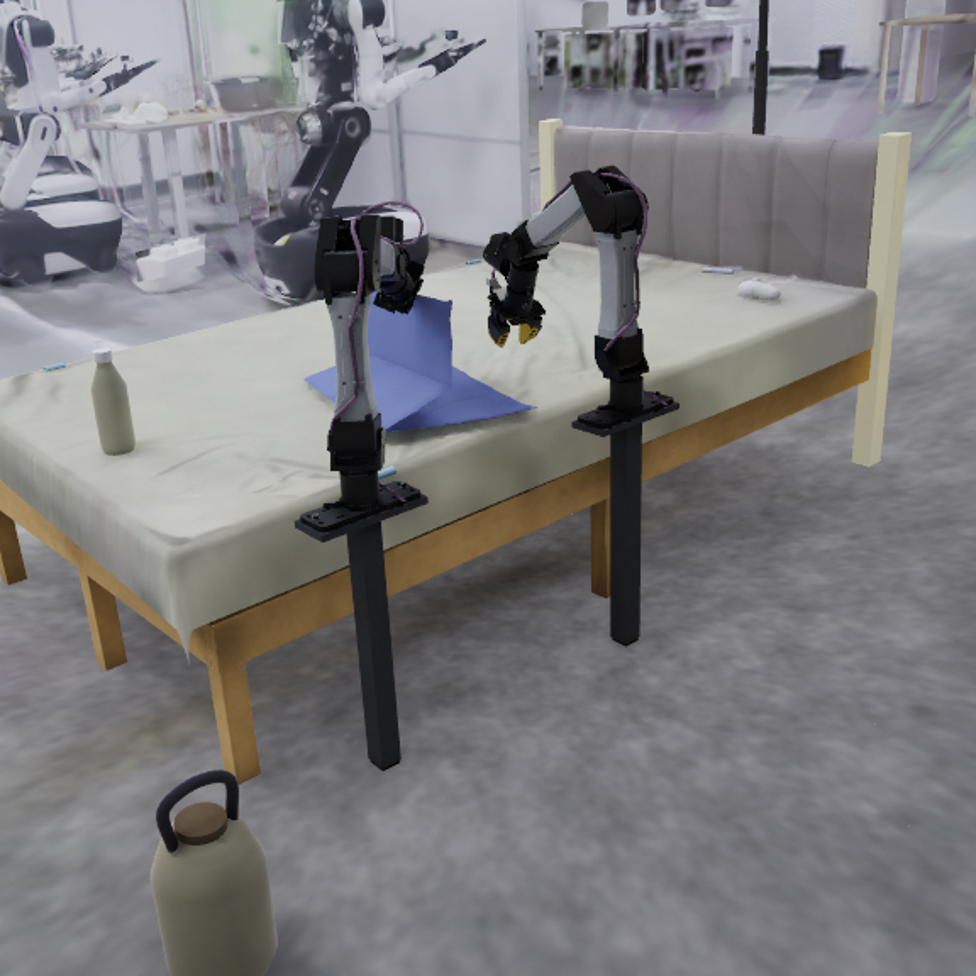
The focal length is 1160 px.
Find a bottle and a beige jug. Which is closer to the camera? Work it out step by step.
Bottle: at (107, 419), depth ≈ 219.0 cm
Beige jug: at (190, 893), depth ≈ 152.9 cm
Compare the depths: 152.9 < 219.0
Closer: beige jug
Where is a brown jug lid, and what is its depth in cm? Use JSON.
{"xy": [187, 829], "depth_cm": 155.2}
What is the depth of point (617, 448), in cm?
222.1
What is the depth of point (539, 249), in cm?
226.8
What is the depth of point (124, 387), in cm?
219.1
